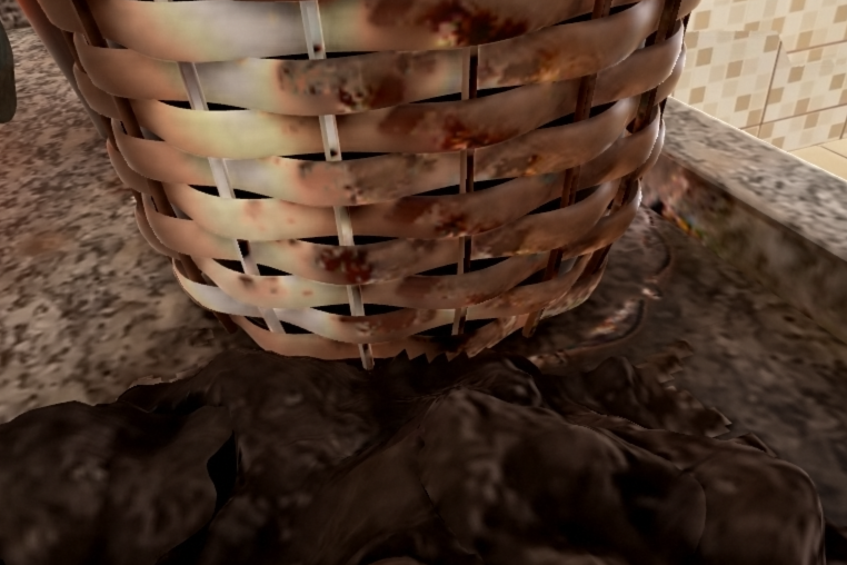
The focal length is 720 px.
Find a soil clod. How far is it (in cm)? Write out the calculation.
Position in the image: (542, 512)
Endpoints: (418, 455), (694, 551)
Size in the image = √((694 - 418)² + (551 - 455)²) = 292 px
True size ≈ 4.4 cm
Distance from the camera = focal length × true size / size in the image = 720 × 4.4 / 292 = 10.8 cm
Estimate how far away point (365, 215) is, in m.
0.166
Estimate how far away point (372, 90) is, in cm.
14.1
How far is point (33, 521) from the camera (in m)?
0.129
